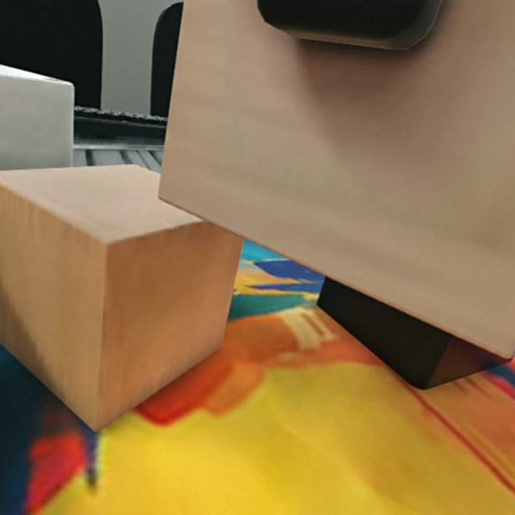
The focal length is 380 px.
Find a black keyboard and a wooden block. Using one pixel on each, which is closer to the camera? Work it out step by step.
Black keyboard: pixel (89, 122), depth: about 44.1 cm
Wooden block: pixel (78, 313), depth: about 9.7 cm
Depths: 9.7 < 44.1
Closer to the camera: wooden block
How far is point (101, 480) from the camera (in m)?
0.10
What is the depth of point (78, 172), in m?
0.13
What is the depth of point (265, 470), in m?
0.11
